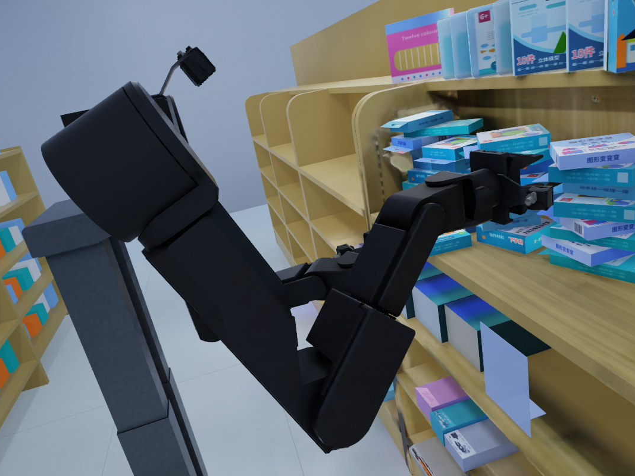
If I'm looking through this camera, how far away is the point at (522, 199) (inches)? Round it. Approximately 24 inches
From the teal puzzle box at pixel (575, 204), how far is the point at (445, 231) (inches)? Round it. Approximately 11 inches
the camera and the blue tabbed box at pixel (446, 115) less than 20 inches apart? No
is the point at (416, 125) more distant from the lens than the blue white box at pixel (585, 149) Yes
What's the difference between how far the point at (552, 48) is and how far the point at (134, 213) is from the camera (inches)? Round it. Approximately 16 inches
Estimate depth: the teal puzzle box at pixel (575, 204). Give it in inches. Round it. Approximately 29 inches
